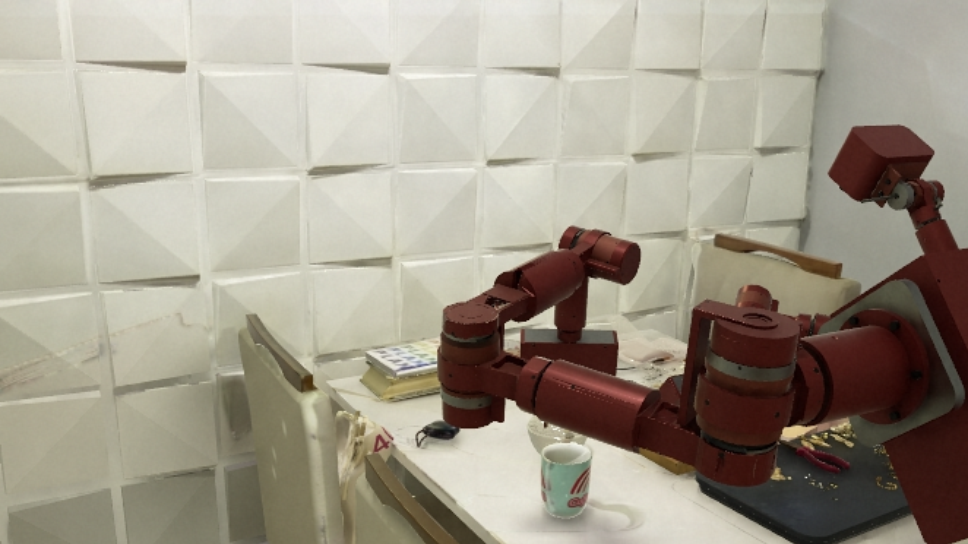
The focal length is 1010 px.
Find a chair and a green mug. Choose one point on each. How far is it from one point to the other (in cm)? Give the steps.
Chair: pixel (309, 530), depth: about 177.7 cm
Green mug: pixel (559, 489), depth: about 162.7 cm
Offset in the image plane: about 44.8 cm
Depth offset = 177.7 - 162.7 = 15.0 cm
Total distance = sqrt(offset in the image plane^2 + depth offset^2) = sqrt(44.8^2 + 15.0^2) = 47.2 cm
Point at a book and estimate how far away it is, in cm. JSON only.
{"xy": [399, 356], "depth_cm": 218.2}
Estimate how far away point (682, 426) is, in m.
1.063
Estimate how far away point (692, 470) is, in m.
1.845
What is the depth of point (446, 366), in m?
1.167
